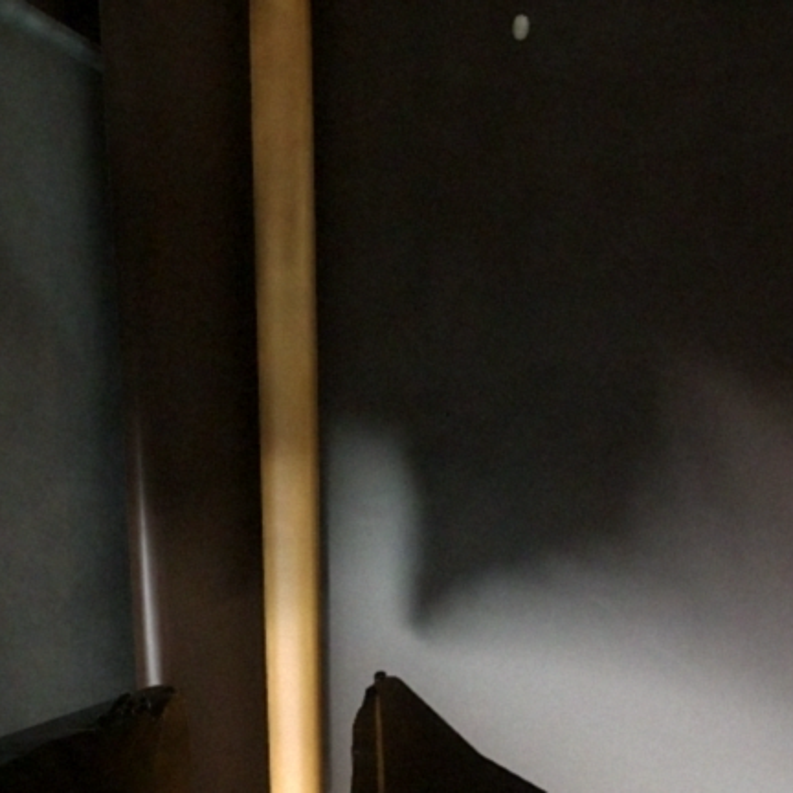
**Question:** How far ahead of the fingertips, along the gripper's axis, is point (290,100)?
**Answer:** Roughly 1.5 centimeters ahead of the tips.

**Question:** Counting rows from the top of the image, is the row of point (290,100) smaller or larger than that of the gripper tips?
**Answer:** The row number is smaller for point (290,100).

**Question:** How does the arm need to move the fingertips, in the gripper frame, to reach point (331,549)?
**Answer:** Head 0.3 centimeters to the right, 1.5 centimeters up and 2.1 centimeters forward.

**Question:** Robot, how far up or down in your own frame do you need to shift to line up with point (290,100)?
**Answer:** 7.4 centimeters up in the wrist view.

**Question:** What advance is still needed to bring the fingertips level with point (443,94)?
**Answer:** 1.5 centimeters.

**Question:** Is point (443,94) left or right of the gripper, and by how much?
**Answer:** I'd say 1.8 centimeters to the right.

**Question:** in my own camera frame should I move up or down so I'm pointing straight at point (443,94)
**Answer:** The answer is up.

